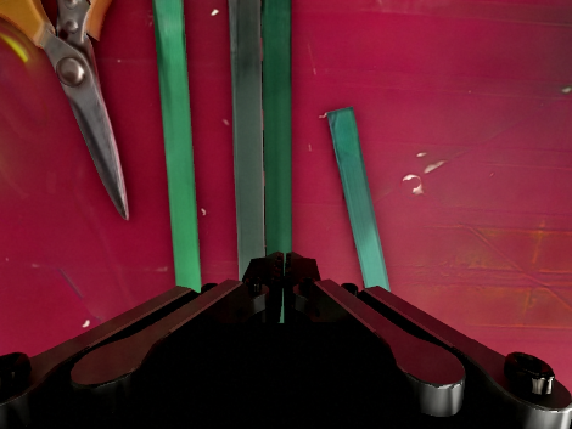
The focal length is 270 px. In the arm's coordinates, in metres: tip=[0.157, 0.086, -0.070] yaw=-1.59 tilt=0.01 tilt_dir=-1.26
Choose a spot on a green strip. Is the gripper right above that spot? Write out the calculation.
Green strip: at (282, 165)
Going straight down, the gripper lands at: (285, 248)
Gap right in the image ≈ -0.002 m
Gap up in the image ≈ 0.052 m
Image right, in the arm's axes = (cos(yaw), sin(yaw)) = (cos(-1.59), sin(-1.59)) = (-0.019, -1.000)
Image up, in the arm's axes = (-sin(yaw), cos(yaw)) = (1.000, -0.019)
Move = gap right · image right + gap up · image up = -0.002 · (-0.019, -1.000) + 0.052 · (1.000, -0.019) = (0.052, 0.001) m
Target = tip + move = (0.157, 0.086) + (0.052, 0.001) = (0.209, 0.087) m
Length of the move = √(0.052² + 0.001²) = 0.052 m
Lined up (within 0.02 m)? 0.052 ≥ 0.02, so no
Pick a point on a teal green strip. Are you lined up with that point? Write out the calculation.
Teal green strip: at (348, 170)
Going straight down, the gripper lands at: (285, 248)
Gap right in the image ≈ 0.039 m
Gap up in the image ≈ 0.049 m
Image right, in the arm's axes = (cos(yaw), sin(yaw)) = (cos(-1.59), sin(-1.59)) = (-0.019, -1.000)
Image up, in the arm's axes = (-sin(yaw), cos(yaw)) = (1.000, -0.019)
Move = gap right · image right + gap up · image up = 0.039 · (-0.019, -1.000) + 0.049 · (1.000, -0.019) = (0.048, -0.040) m
Target = tip + move = (0.157, 0.086) + (0.048, -0.040) = (0.205, 0.046) m
Length of the move = √(0.048² + (-0.040)²) = 0.062 m
Lined up (within 0.02 m)? 0.062 ≥ 0.02, so no
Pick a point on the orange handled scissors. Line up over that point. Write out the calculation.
Orange handled scissors: at (74, 78)
Going straight down, the gripper lands at: (285, 248)
Gap right in the image ≈ -0.115 m
Gap up in the image ≈ 0.098 m
Image right, in the arm's axes = (cos(yaw), sin(yaw)) = (cos(-1.59), sin(-1.59)) = (-0.019, -1.000)
Image up, in the arm's axes = (-sin(yaw), cos(yaw)) = (1.000, -0.019)
Move = gap right · image right + gap up · image up = -0.115 · (-0.019, -1.000) + 0.098 · (1.000, -0.019) = (0.100, 0.113) m
Target = tip + move = (0.157, 0.086) + (0.100, 0.113) = (0.257, 0.199) m
Length of the move = √(0.100² + 0.113²) = 0.151 m
Lined up already (within 0.02 m)? 0.151 ≥ 0.02, so no
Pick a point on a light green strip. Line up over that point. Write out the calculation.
Light green strip: at (179, 130)
Going straight down, the gripper lands at: (285, 248)
Gap right in the image ≈ -0.062 m
Gap up in the image ≈ 0.072 m
Image right, in the arm's axes = (cos(yaw), sin(yaw)) = (cos(-1.59), sin(-1.59)) = (-0.019, -1.000)
Image up, in the arm's axes = (-sin(yaw), cos(yaw)) = (1.000, -0.019)
Move = gap right · image right + gap up · image up = -0.062 · (-0.019, -1.000) + 0.072 · (1.000, -0.019) = (0.073, 0.061) m
Target = tip + move = (0.157, 0.086) + (0.073, 0.061) = (0.230, 0.147) m
Length of the move = √(0.073² + 0.061²) = 0.095 m
Lined up already (within 0.02 m)? 0.095 ≥ 0.02, so no
